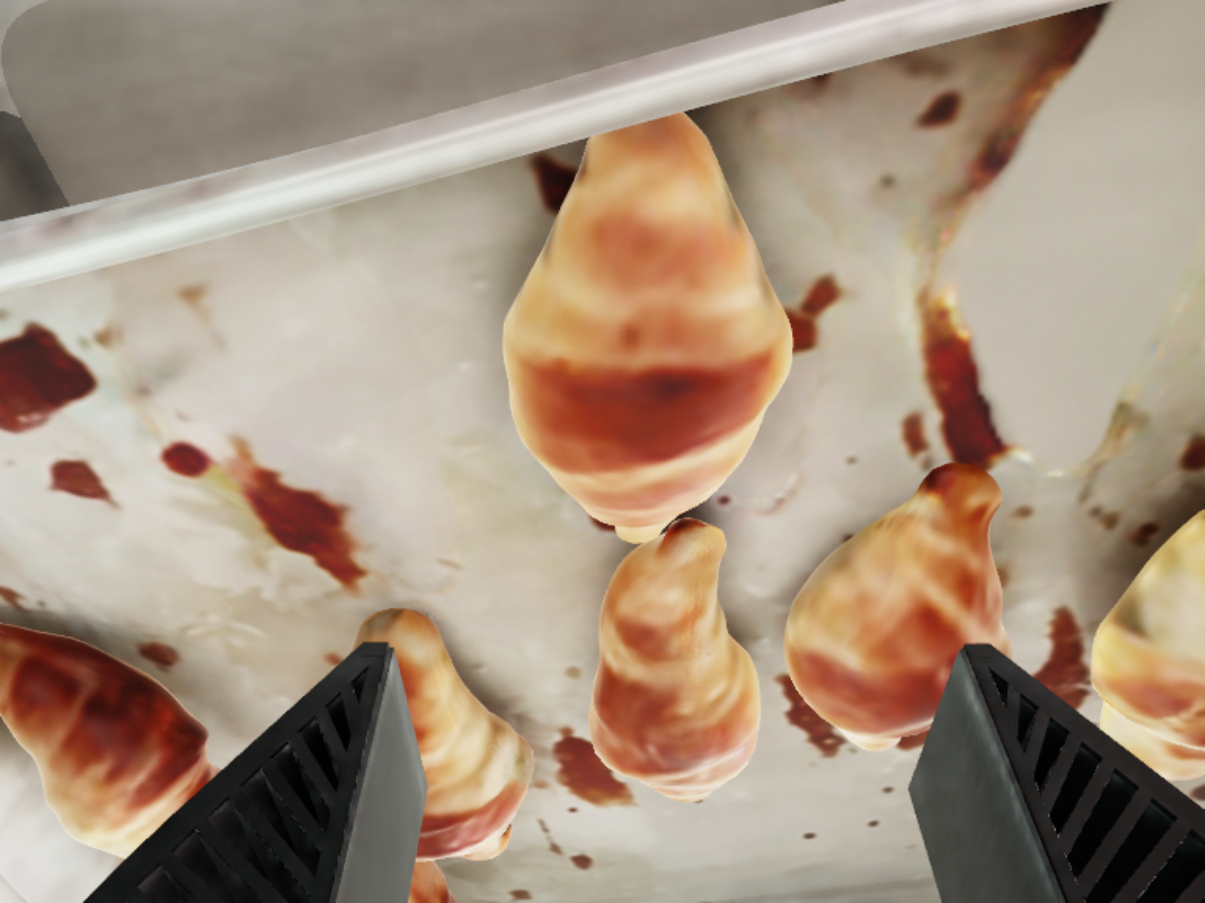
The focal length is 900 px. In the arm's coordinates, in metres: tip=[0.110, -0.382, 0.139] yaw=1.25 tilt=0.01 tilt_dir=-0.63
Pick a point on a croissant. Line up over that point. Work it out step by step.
Croissant: pixel (637, 323)
Spot straight below the gripper: (652, 441)
Gap right in the image ≈ -0.003 m
Gap up in the image ≈ 0.018 m
Image right, in the arm's axes = (cos(yaw), sin(yaw)) = (cos(1.25), sin(1.25)) = (0.315, 0.949)
Image up, in the arm's axes = (-sin(yaw), cos(yaw)) = (-0.949, 0.315)
Move = gap right × image right + gap up × image up = -0.003 × (0.315, 0.949) + 0.018 × (-0.949, 0.315) = (-0.018, 0.003) m
Goal = tip + move = (0.110, -0.382) + (-0.018, 0.003) = (0.092, -0.379) m
Distance to move = √((-0.018)² + 0.003²) = 0.018 m
Lined up before the move (within 0.02 m)? 0.018 < 0.02, so yes
